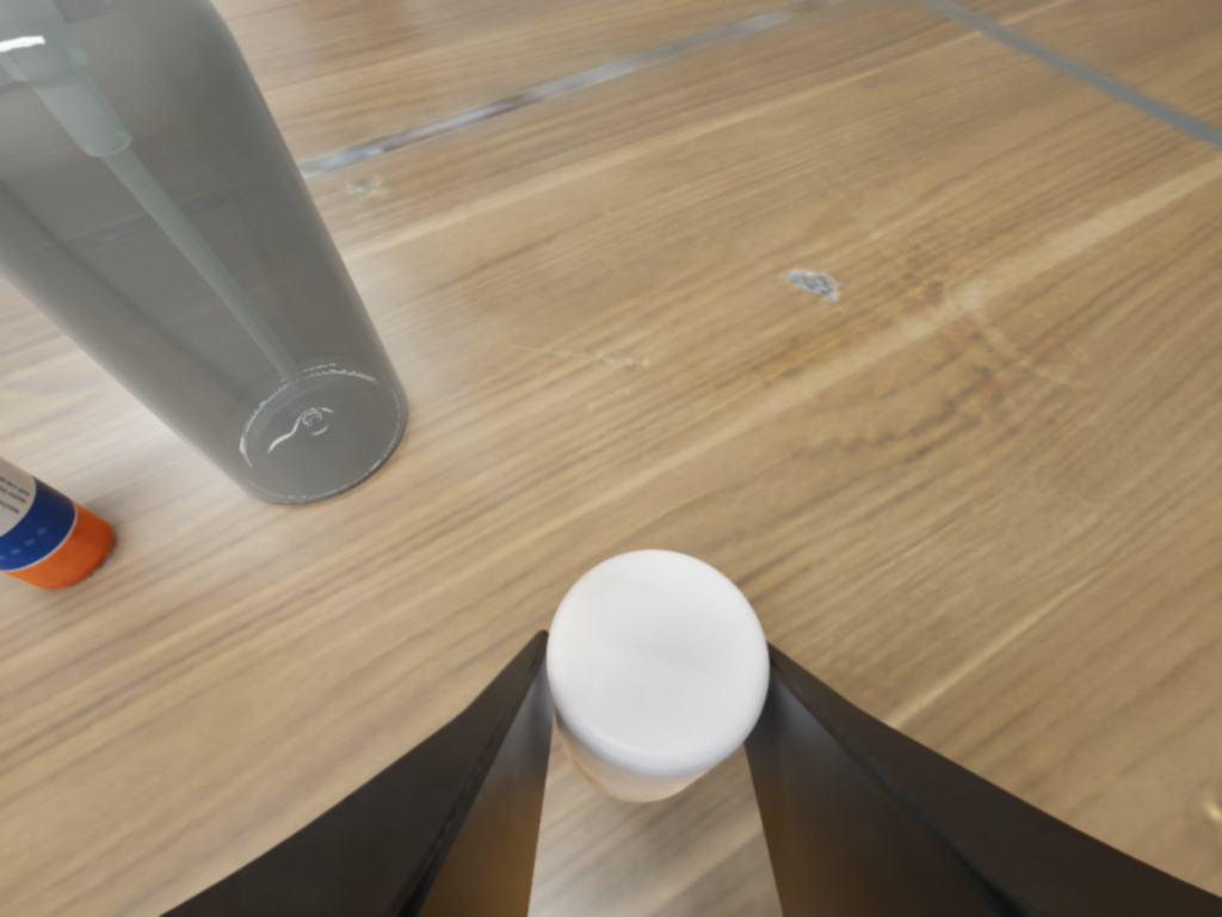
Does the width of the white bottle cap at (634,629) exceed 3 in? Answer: no
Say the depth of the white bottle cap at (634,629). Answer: about 3.4 in
